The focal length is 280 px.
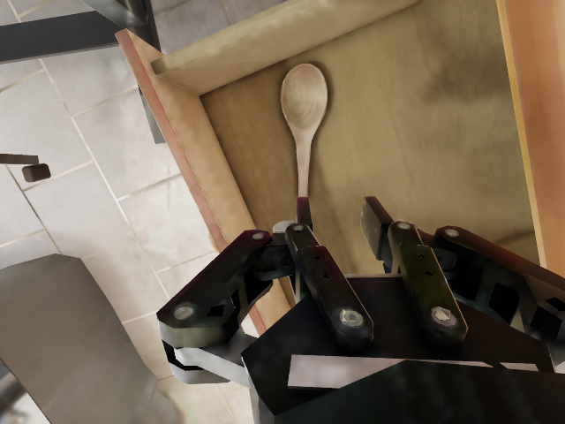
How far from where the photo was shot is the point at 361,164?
37.2cm

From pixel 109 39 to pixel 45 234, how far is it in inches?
30.41

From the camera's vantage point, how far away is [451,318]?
0.07 m

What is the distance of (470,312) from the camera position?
0.284ft

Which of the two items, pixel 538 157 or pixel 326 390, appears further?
pixel 538 157

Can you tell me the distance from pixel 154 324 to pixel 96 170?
652 millimetres

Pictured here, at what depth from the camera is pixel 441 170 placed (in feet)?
1.23

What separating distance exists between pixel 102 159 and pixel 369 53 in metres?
0.99

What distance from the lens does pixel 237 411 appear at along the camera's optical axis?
50.83 inches

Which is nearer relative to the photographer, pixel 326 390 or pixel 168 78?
pixel 326 390

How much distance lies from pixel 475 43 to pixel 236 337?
421 millimetres

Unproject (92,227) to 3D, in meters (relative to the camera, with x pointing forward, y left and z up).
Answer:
(1.074, 0.718, -0.058)

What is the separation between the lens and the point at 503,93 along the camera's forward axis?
0.35 meters

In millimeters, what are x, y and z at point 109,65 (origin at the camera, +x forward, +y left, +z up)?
(922, 559, 473)

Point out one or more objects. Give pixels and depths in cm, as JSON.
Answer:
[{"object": "wooden spoon", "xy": [304, 123], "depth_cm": 34.8}]

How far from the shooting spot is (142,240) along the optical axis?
1082 mm

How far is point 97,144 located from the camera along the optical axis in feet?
3.25
